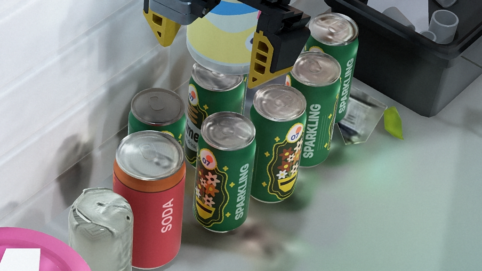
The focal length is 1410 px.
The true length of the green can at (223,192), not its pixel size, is 0.13 metres.
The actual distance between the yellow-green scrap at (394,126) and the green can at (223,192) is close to 0.25 metres.
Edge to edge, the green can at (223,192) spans 0.06 metres.
